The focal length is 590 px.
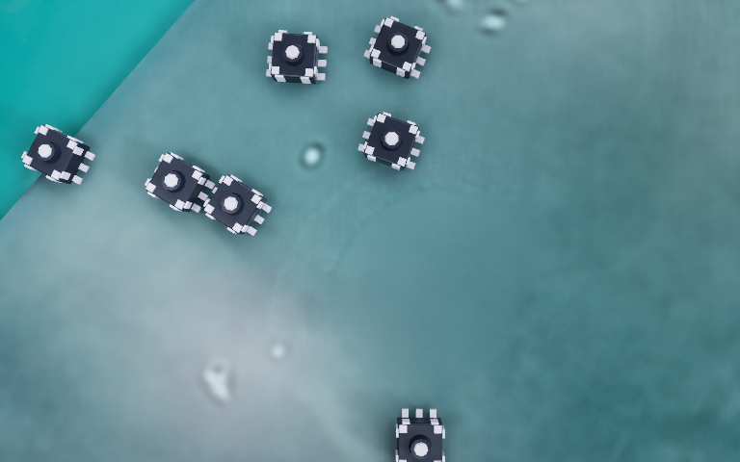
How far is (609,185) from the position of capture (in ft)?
0.34

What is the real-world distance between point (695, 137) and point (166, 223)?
0.312ft

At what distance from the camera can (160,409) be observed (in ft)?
0.34

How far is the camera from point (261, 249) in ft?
0.34

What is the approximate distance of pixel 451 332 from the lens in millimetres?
103

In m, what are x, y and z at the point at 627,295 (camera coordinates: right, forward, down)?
(0.045, 0.103, 0.011)

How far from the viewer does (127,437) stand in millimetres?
104

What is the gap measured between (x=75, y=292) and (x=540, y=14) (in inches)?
3.80

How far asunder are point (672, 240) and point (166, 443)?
9.6 cm

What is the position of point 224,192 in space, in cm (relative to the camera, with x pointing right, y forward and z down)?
(-2.5, 10.0, -0.7)

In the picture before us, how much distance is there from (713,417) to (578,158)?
0.05 metres

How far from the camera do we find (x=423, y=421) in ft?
0.33

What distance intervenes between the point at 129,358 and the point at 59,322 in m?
0.01

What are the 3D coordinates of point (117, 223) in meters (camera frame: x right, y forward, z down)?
(-0.045, 0.105, -0.001)

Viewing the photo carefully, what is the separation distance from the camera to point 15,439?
0.10 metres

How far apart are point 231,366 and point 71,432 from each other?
31mm

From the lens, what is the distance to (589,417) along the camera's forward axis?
102 mm

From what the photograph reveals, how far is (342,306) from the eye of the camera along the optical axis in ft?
0.34
